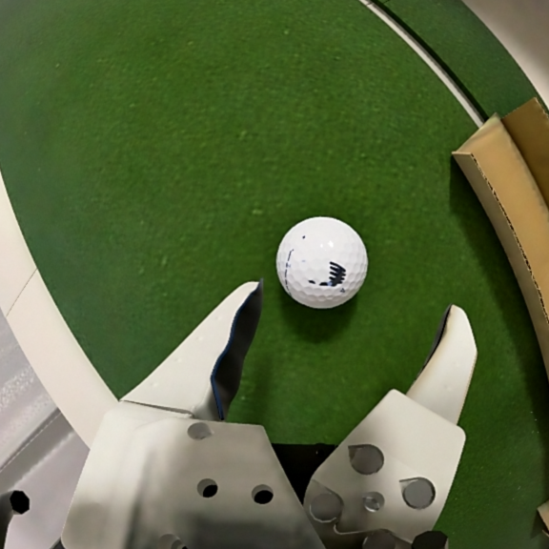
Ranking the spot at pixel (530, 226) and the white golf ball seen at (313, 258) by depth, the farther comes out as the spot at pixel (530, 226).
Seen from the camera, the spot at pixel (259, 368) lies at a depth of 173mm.
From the spot at pixel (257, 187) to the white golf ball seen at (313, 258) it is 64mm.
In camera coordinates, the spot at pixel (297, 74) has a depth of 155mm.
The depth at the spot at pixel (257, 187) is 164mm.
The depth at the spot at pixel (193, 152) is 166mm.
Seen from the camera, of the spot at pixel (90, 308) and the spot at pixel (241, 342) the further one is the spot at pixel (90, 308).
